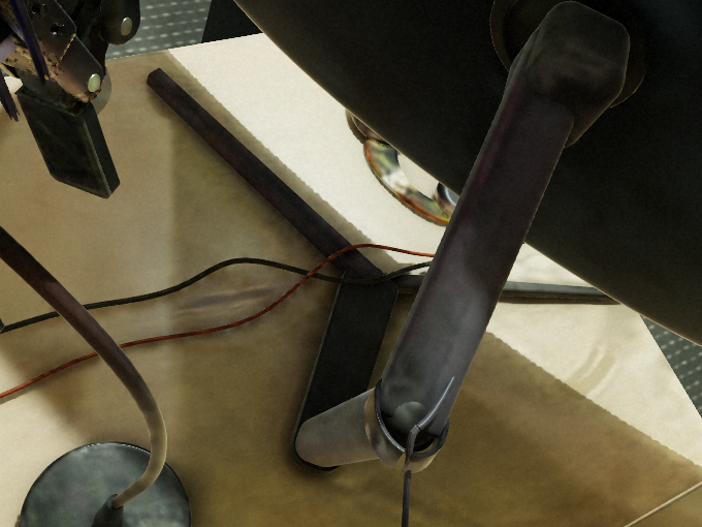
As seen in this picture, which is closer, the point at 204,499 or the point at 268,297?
the point at 204,499

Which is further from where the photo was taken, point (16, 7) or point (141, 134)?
point (141, 134)

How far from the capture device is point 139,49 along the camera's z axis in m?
1.78

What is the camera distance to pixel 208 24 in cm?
165.3

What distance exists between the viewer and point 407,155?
0.71 meters

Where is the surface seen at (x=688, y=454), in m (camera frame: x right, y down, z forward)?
(0.324, 0.183, 0.829)

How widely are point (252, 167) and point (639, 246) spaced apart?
352 millimetres

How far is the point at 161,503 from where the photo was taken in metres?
0.64

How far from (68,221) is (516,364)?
0.42 m

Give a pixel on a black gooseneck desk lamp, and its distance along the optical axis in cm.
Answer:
(97, 522), 60.4 cm

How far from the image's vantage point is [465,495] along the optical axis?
2.425 ft

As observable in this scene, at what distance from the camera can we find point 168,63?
2.773 feet

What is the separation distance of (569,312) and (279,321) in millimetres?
297

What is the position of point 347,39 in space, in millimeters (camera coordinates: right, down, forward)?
(-3, -165, 650)

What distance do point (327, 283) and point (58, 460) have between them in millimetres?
277

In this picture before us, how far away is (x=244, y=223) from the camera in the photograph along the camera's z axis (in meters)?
0.79

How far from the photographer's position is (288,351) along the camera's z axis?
0.75 meters

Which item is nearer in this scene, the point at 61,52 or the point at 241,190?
the point at 61,52
